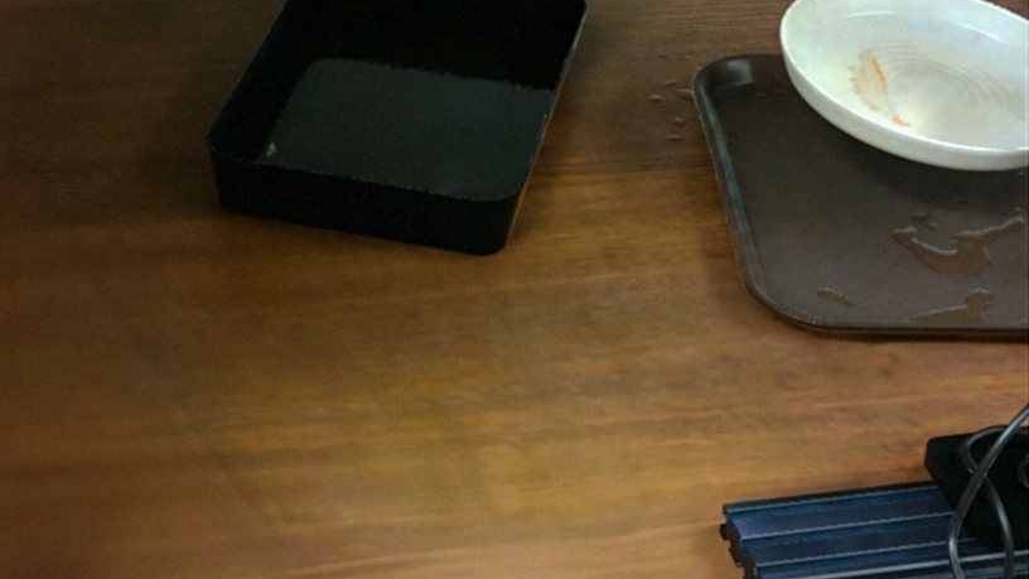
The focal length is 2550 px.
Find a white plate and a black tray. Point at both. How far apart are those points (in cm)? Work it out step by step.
White plate: at (889, 47), depth ≈ 152.3 cm
Black tray: at (368, 141), depth ≈ 153.9 cm
Offset across the image ≈ 31.6 cm
Depth offset = 153.9 − 152.3 = 1.6 cm
Straight-line distance = √(offset across the image² + depth offset²) = √(31.6² + 1.6²) = 31.6 cm
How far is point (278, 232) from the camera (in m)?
1.461
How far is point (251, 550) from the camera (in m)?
1.222
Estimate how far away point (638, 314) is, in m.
1.405
